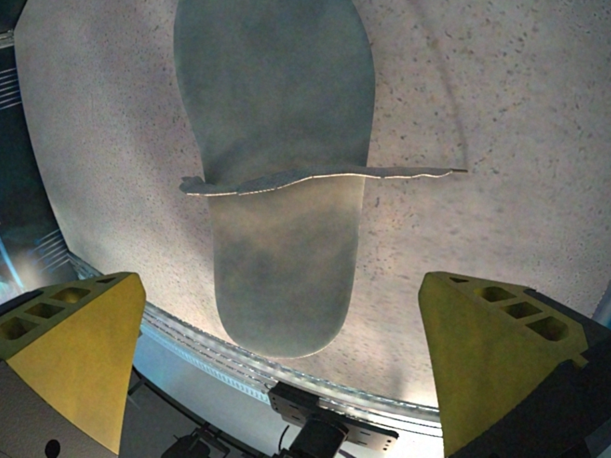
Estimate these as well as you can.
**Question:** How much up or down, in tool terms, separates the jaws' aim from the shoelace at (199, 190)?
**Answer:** 1.3 centimeters up.

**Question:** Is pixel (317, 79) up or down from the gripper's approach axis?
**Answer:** It's up.

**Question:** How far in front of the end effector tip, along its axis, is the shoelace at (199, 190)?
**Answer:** Approximately 5.2 centimeters.

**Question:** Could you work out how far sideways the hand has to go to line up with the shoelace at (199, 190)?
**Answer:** 3.9 centimeters to the left, roughly.

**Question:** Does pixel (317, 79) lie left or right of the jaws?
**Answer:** I'd say right.

